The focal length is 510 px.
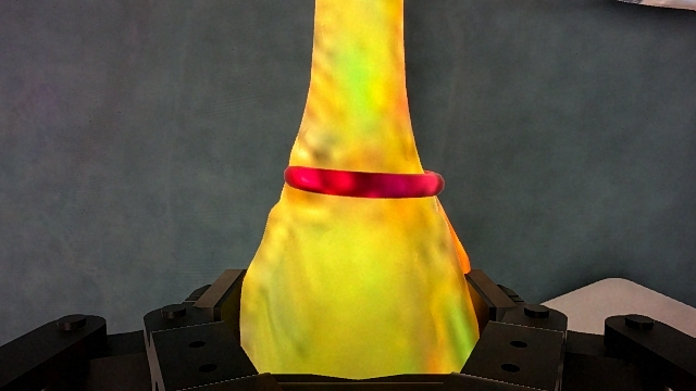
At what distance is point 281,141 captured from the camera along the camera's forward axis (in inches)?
13.44

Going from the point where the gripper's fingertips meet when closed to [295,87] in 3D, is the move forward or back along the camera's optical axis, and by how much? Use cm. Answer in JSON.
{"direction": "forward", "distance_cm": 18.8}

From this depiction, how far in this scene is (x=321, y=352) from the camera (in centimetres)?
10.8

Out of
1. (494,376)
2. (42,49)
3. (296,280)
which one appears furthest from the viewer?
(42,49)

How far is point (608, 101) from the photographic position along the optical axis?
33.9 cm

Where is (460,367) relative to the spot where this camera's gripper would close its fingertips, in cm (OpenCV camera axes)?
(2.5, 0.8, -3.1)

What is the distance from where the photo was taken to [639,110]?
339 mm

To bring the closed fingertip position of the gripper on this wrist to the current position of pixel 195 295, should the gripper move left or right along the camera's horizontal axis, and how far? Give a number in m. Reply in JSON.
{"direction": "left", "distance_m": 0.042}

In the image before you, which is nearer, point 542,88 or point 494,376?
point 494,376

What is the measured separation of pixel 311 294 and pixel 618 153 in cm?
30.2

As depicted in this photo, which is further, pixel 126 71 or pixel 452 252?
pixel 126 71

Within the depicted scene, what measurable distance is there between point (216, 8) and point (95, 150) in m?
0.12

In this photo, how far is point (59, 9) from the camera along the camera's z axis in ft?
1.09

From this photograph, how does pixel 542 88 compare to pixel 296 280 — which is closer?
pixel 296 280

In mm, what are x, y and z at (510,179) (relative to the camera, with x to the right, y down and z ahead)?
(110, -11, 344)

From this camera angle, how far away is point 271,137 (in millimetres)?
341

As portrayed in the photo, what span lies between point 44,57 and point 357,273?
1.050 ft

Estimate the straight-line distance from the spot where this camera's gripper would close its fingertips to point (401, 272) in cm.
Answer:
4.0

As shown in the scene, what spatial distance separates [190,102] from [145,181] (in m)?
0.06

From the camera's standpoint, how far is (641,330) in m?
0.10

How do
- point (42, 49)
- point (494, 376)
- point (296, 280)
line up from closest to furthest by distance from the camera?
1. point (494, 376)
2. point (296, 280)
3. point (42, 49)

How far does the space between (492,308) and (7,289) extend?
0.36 meters

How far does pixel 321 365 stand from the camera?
108 millimetres

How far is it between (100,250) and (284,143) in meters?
0.15

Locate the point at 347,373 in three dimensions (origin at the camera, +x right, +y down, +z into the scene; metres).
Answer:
(0.000, 0.037, 0.107)

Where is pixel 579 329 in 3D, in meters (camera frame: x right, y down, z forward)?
(0.133, 0.077, 0.293)

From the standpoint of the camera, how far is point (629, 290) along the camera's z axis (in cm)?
31.6
